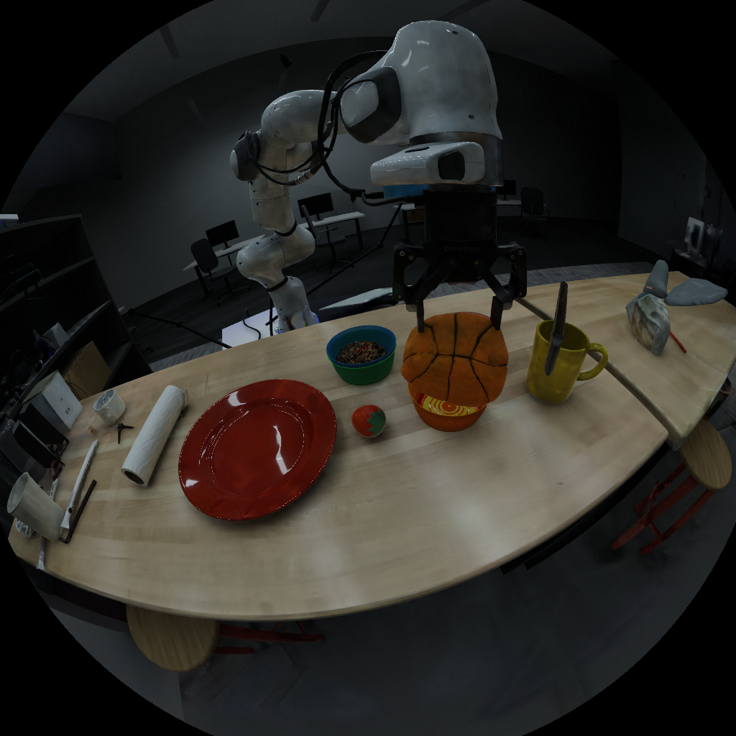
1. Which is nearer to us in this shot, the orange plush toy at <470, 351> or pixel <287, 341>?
The orange plush toy at <470, 351>.
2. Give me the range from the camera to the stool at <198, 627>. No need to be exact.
0.34 meters.
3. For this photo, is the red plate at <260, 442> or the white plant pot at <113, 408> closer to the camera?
The red plate.
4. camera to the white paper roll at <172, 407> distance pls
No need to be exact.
0.43 meters.
